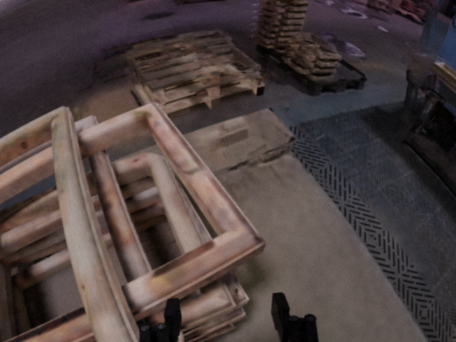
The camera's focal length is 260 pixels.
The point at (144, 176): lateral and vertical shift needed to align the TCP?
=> 0.134 meters left, 0.023 meters up.
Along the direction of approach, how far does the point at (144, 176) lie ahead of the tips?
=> About 0.331 meters.
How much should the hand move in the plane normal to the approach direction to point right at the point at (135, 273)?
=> 0.101 meters left, 0.050 meters down.
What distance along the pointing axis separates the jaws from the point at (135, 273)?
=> About 0.119 meters.
